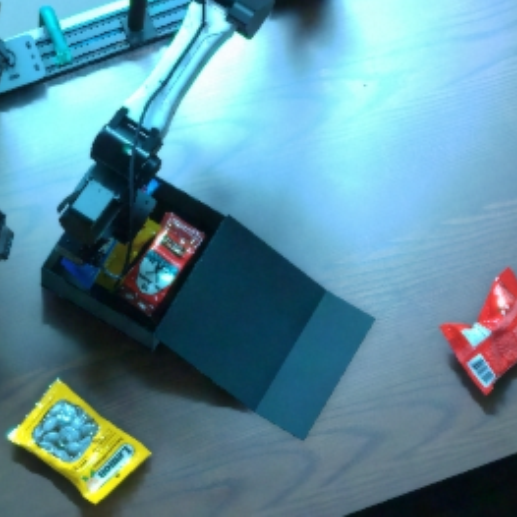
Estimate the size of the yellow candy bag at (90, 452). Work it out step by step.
True size: about 15.6 cm
Edge pixels: (33, 408), (124, 479)
Size in pixels = sqrt((124 - 33)^2 + (479 - 408)^2) = 115 px
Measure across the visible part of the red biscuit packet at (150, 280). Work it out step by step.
True size: about 14.7 cm
Edge pixels: (129, 312), (188, 224)
Size in pixels = sqrt((188 - 129)^2 + (312 - 224)^2) = 106 px
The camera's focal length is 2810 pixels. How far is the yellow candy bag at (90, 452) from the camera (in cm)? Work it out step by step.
Distance from the camera = focal length * true size / size in pixels = 2810 * 15.6 / 115 = 381.2 cm
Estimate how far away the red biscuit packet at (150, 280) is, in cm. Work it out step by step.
Distance from the camera = focal length * true size / size in pixels = 2810 * 14.7 / 106 = 389.7 cm
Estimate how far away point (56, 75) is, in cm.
398.2
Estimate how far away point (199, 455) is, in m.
3.811
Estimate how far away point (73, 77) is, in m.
3.988
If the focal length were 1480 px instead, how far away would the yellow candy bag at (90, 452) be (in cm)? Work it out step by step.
Distance from the camera = focal length * true size / size in pixels = 1480 * 15.6 / 115 = 200.8 cm
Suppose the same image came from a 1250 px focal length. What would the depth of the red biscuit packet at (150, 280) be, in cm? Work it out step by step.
Distance from the camera = focal length * true size / size in pixels = 1250 * 14.7 / 106 = 173.3 cm
